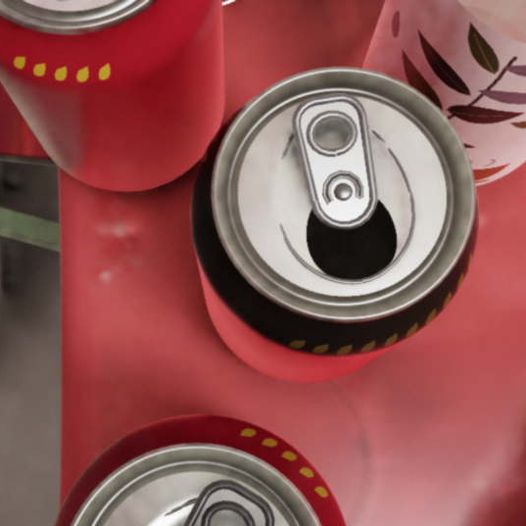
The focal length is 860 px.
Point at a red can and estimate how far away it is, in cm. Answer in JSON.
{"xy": [292, 287], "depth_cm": 18.4}
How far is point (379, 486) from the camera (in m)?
0.283
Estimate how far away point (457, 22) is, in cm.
20.0
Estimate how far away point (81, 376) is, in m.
0.291
